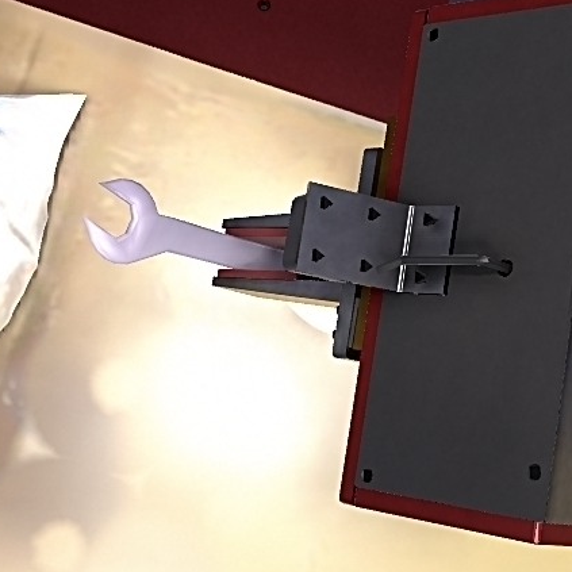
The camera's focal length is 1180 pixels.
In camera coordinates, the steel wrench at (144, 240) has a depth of 40.4 centimeters.
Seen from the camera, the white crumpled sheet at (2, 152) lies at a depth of 58.9 centimeters.
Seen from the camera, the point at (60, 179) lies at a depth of 64.2 centimeters.
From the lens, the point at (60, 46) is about 65.0 centimeters away.
